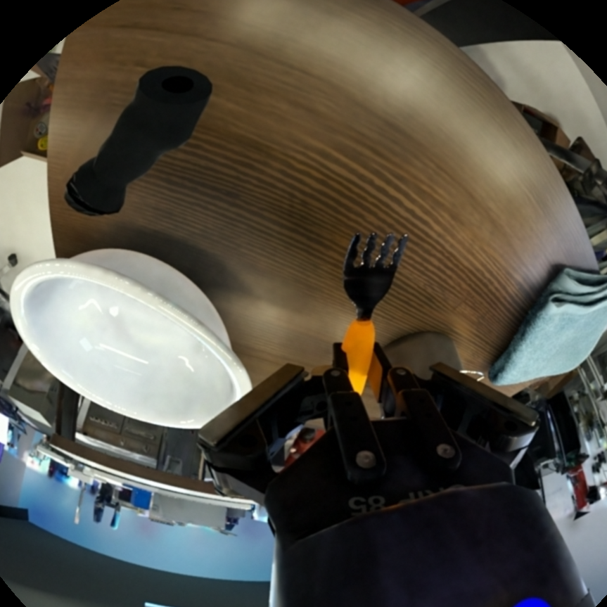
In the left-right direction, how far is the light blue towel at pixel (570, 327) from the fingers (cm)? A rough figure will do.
right by 23 cm
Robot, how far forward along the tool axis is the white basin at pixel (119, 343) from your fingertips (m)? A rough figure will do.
0.05 m
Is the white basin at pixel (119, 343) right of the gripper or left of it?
left
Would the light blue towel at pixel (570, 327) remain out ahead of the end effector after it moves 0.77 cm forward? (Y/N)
Y
